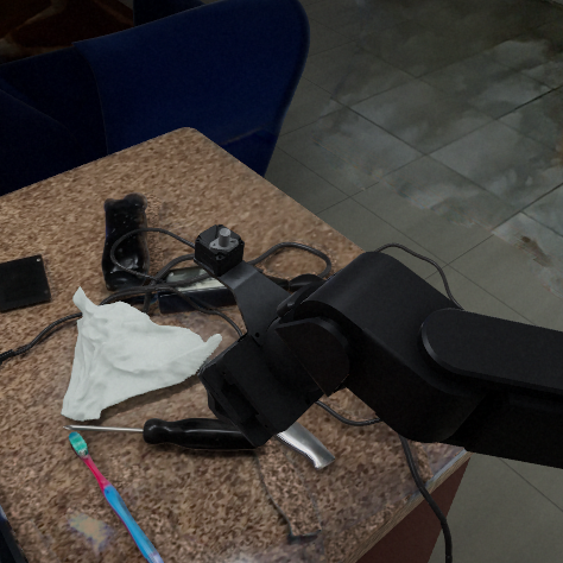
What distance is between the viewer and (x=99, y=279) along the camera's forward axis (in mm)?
835

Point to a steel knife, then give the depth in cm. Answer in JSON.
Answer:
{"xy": [318, 454], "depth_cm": 65.5}

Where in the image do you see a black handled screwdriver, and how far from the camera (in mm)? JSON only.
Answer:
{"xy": [226, 438], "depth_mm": 647}

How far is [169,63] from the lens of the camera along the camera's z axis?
1.55m

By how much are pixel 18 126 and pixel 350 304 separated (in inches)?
57.80

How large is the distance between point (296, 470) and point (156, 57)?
1.15 meters

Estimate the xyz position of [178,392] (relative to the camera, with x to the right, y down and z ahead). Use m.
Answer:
(-0.107, 0.117, 0.716)

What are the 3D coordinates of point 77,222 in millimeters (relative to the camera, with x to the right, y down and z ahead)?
(-269, -78, 913)

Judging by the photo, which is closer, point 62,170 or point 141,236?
point 141,236

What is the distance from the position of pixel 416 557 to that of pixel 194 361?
506 millimetres

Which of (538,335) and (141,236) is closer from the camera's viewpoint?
(538,335)

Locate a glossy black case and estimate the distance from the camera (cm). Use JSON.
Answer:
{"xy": [133, 217], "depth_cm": 84.6}

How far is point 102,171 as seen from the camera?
39.30 inches

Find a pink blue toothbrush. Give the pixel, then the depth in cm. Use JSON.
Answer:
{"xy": [144, 545], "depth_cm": 58.5}

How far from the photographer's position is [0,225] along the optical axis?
905 millimetres

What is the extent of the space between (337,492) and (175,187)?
1.704 feet

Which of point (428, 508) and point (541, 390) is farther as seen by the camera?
point (428, 508)

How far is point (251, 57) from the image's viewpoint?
5.522 feet

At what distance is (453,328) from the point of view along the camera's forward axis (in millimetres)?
360

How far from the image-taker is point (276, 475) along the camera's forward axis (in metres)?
0.65

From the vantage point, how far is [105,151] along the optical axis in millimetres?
1997

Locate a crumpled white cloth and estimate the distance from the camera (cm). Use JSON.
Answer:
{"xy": [113, 353], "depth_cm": 69.6}
